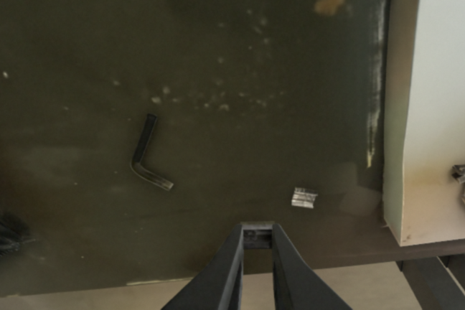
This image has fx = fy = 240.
Query: In the wrist camera image, what side-to-side and up-down translation aligns the tool tip with the hex key at (143,145)?
A) 68 millimeters left, then 23 millimeters down
B) 68 millimeters right, then 23 millimeters down
C) 68 millimeters right, then 23 millimeters up
D) 68 millimeters left, then 23 millimeters up
Result: D)
Query: How far into the scene is the hex key at (143,145), counting from the camera?
A) 141 millimeters
B) 66 millimeters
Result: A)
